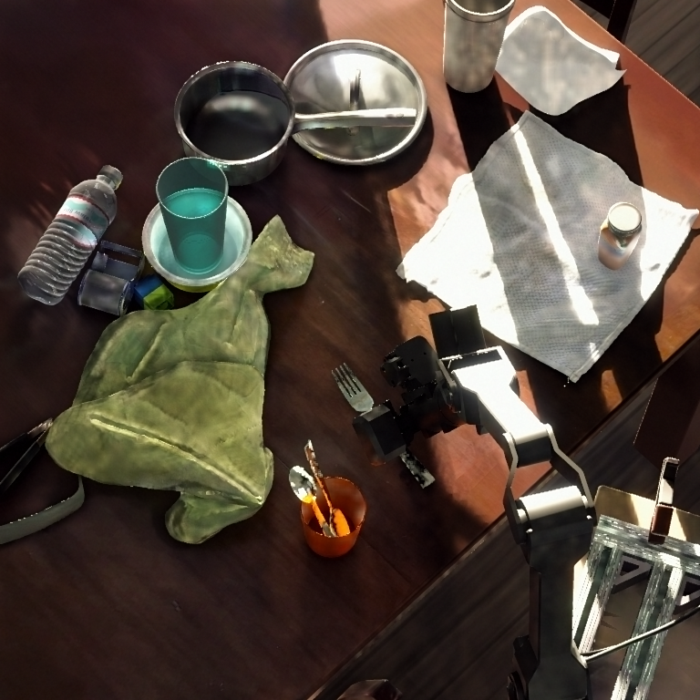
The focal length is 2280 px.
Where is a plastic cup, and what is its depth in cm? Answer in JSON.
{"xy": [198, 215], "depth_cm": 286.3}
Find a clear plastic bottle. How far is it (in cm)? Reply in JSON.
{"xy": [58, 245], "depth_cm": 281.7}
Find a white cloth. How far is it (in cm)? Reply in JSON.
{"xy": [557, 73], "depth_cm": 298.7}
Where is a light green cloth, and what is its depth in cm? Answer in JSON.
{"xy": [156, 387], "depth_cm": 273.7}
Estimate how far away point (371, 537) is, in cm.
272.9
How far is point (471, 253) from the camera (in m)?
2.902
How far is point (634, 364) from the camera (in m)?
2.847
